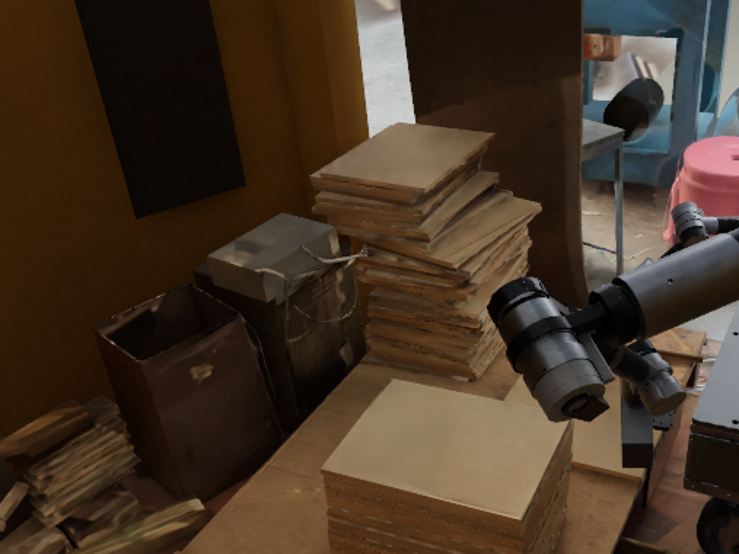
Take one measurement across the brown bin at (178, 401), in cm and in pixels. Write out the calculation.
Real span ≈ 41.7 cm
Edge pixels: (157, 297), (224, 490)
Span in pixels = √((224 − 157)² + (490 − 297)²) = 204 px
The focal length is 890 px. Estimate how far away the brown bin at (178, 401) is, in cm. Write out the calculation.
Distance = focal length × real span / span in pixels = 890 × 41.7 / 204 = 181.9 cm
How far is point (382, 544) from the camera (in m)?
1.353
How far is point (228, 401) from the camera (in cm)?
175.3
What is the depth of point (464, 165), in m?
1.888
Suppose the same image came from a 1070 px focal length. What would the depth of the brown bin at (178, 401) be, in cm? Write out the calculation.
Distance = focal length × real span / span in pixels = 1070 × 41.7 / 204 = 218.7 cm
